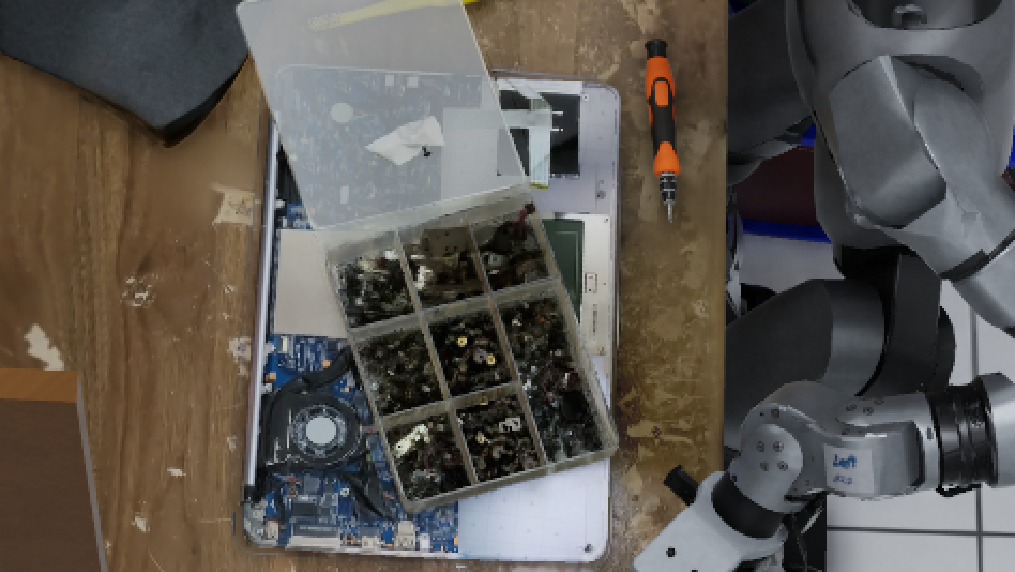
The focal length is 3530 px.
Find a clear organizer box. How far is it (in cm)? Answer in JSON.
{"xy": [420, 108], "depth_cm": 237.9}
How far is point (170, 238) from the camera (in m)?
2.343
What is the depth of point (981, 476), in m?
2.147
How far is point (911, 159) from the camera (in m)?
2.098
